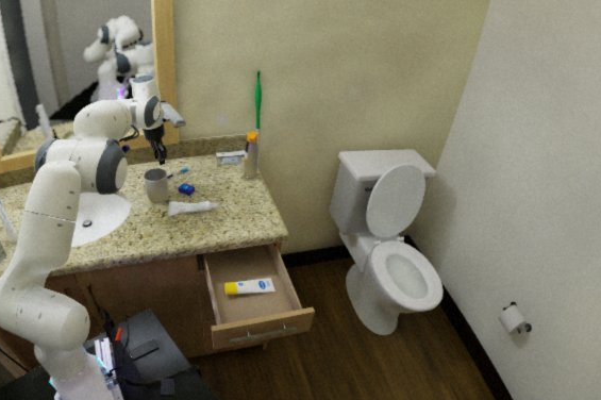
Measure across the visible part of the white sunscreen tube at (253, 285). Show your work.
Physical size ≈ 17.2 cm
Edges: (224, 289), (273, 284)
Size in the image = √((273 − 224)² + (289 − 284)²) = 49 px
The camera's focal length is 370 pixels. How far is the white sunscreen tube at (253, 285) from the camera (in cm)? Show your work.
Distance from the camera = focal length × physical size / size in the image = 370 × 17.2 / 49 = 129.9 cm
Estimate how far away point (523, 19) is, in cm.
113.1
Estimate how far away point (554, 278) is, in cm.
129.7
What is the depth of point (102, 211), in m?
1.453
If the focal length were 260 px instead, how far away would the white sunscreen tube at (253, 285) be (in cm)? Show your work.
Distance from the camera = focal length × physical size / size in the image = 260 × 17.2 / 49 = 91.3 cm
